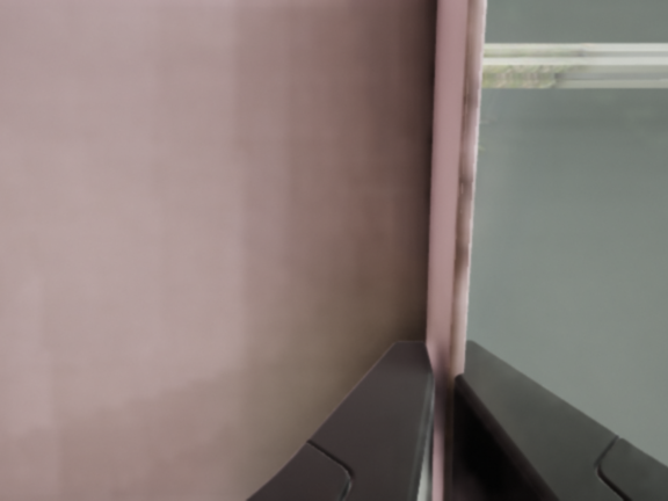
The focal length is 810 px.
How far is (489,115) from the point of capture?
71.7 cm

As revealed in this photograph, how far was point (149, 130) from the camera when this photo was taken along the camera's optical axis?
0.11 m

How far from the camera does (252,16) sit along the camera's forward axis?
0.341 feet

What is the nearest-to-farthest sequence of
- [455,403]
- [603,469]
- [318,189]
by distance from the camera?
[603,469] < [455,403] < [318,189]

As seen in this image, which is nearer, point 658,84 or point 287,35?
point 287,35

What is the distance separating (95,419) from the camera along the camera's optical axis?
12.3 centimetres

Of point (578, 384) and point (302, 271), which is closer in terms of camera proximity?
point (302, 271)

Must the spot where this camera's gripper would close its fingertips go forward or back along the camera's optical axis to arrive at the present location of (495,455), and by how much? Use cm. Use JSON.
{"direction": "back", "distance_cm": 3.3}

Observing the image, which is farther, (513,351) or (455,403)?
(513,351)

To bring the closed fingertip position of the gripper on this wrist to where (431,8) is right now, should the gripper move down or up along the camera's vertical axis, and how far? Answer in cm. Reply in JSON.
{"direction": "up", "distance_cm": 4.8}

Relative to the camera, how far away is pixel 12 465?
0.13m

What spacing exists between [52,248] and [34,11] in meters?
0.03

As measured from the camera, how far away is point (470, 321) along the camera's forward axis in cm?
59.5

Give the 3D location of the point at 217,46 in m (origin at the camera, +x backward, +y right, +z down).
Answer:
(-0.105, -0.015, -0.026)

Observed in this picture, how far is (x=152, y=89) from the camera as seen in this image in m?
0.11

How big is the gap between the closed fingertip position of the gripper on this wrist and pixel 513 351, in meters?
0.49

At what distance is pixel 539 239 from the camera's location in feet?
2.08

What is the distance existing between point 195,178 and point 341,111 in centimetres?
2.2

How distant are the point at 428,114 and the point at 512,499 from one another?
0.179 feet

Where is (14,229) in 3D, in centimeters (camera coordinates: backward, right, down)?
(-11.4, -4.4, -0.3)

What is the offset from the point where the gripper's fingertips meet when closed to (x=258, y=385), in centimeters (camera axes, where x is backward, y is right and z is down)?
(-1.4, -2.4, 0.3)

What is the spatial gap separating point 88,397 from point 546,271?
0.53 metres

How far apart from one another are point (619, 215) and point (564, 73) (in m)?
0.12

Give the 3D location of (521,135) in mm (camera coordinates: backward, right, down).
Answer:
(-702, 163, -100)

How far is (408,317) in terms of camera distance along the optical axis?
0.12 meters

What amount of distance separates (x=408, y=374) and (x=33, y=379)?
61mm

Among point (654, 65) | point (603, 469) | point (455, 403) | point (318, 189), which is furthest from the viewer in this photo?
point (654, 65)
